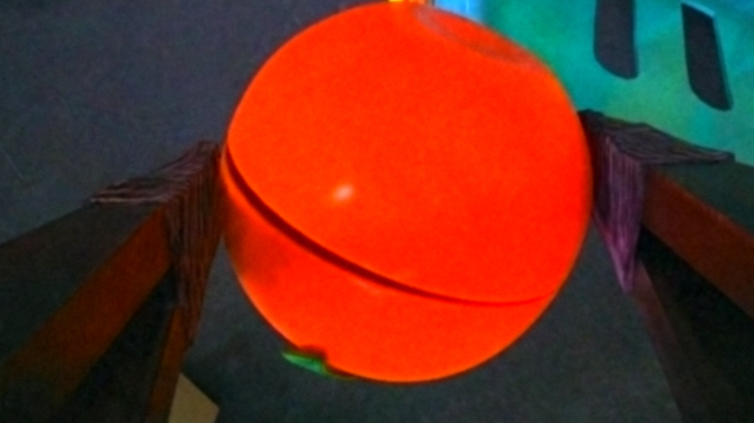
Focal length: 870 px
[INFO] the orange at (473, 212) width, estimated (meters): 0.052
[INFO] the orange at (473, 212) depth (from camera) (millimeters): 112
